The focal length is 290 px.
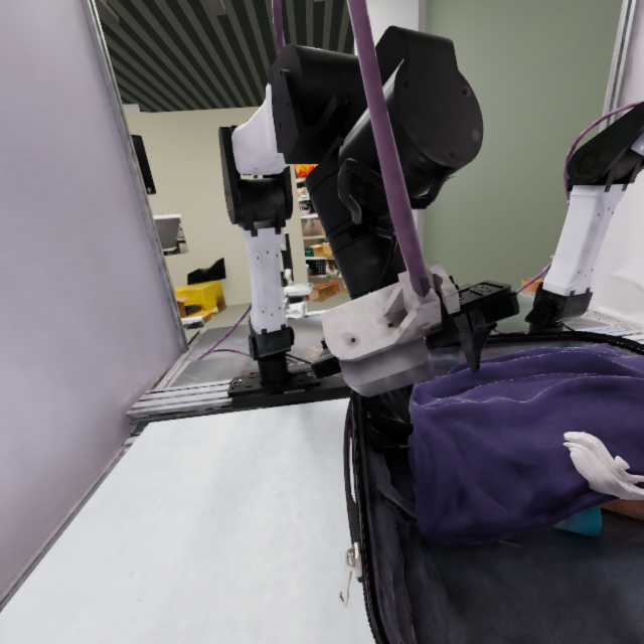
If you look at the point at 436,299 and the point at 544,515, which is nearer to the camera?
the point at 436,299

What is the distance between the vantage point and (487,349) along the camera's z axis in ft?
1.560

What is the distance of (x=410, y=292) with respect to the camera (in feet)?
0.383

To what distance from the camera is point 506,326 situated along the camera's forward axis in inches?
32.02

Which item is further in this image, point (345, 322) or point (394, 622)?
point (394, 622)

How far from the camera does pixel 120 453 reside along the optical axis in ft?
1.673

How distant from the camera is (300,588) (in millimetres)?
279

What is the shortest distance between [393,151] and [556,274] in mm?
658

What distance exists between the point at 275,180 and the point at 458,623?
0.529m

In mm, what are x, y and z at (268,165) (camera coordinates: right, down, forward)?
(-63, -184, 339)

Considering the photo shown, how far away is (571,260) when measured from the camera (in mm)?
545

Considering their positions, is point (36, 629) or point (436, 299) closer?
point (436, 299)

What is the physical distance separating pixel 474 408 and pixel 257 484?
0.300m

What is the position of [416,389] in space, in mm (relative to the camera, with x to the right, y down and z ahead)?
(134, 97, 409)

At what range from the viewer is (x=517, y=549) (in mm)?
260

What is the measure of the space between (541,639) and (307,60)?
0.446 metres

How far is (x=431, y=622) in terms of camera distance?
0.225m
